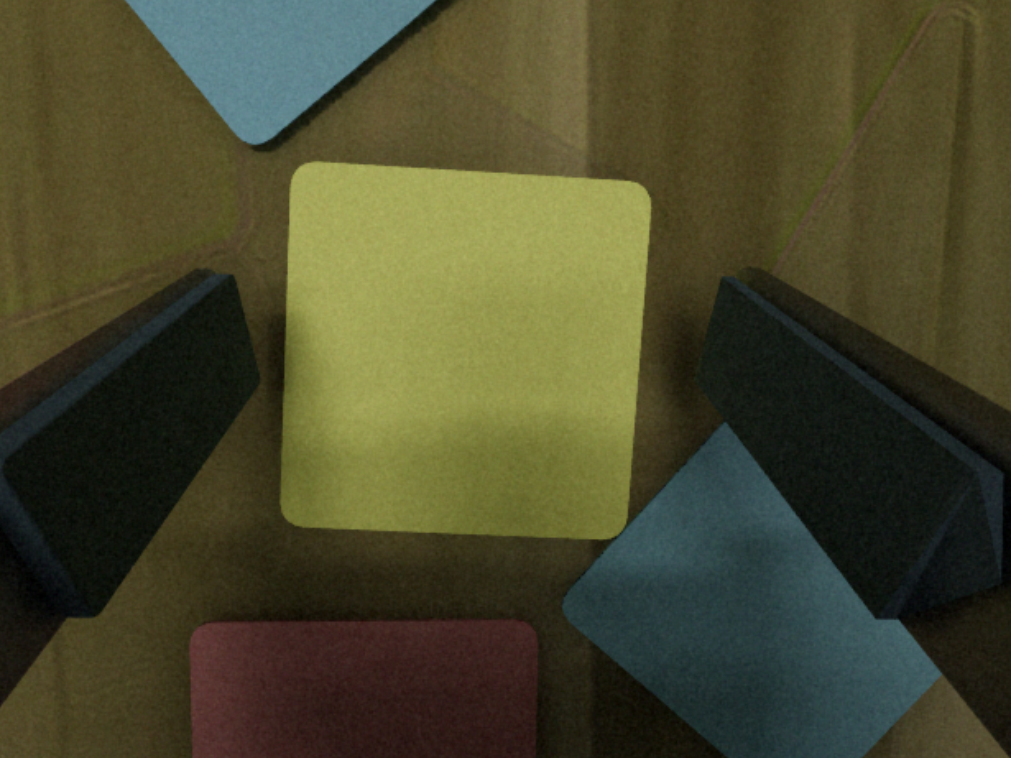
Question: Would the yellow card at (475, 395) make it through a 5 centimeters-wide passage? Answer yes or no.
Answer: no

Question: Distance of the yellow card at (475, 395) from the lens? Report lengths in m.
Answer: 0.099 meters

